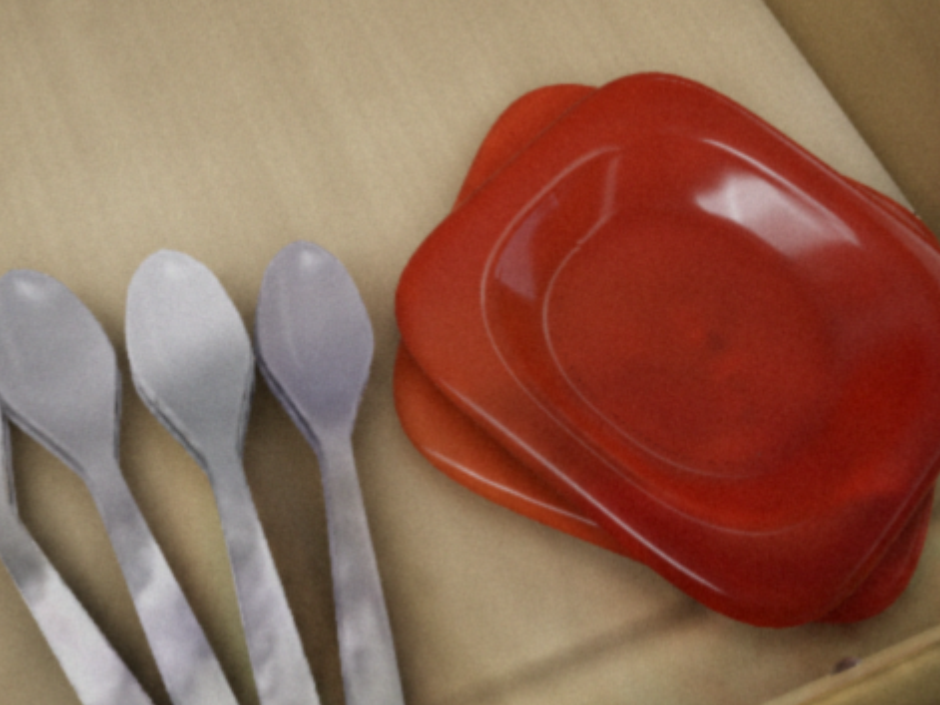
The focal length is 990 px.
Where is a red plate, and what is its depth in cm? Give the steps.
Location: (693, 400)
Endpoints: (498, 170), (917, 505)
Size in pixels = sqrt((917 - 498)^2 + (505 - 170)^2) = 536 px
Physical size ≈ 14.8 cm
Distance from the camera = focal length * physical size / size in pixels = 990 * 14.8 / 536 = 27.3 cm
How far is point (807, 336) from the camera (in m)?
0.301
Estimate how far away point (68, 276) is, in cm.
28.5
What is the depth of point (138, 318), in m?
0.258
